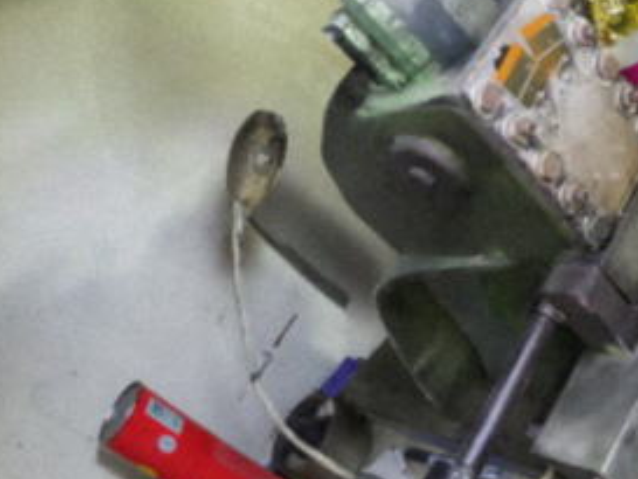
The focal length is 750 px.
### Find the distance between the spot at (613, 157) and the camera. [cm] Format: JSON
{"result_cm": 32.5}

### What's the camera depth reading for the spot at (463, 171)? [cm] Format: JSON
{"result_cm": 33.3}

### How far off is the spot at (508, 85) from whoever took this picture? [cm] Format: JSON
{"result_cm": 29.6}

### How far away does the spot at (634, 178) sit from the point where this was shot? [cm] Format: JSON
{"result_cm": 33.2}

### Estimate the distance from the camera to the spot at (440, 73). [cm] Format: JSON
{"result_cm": 30.6}

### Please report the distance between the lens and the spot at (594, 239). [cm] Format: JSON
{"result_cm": 31.5}

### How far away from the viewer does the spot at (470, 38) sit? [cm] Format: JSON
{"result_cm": 29.9}

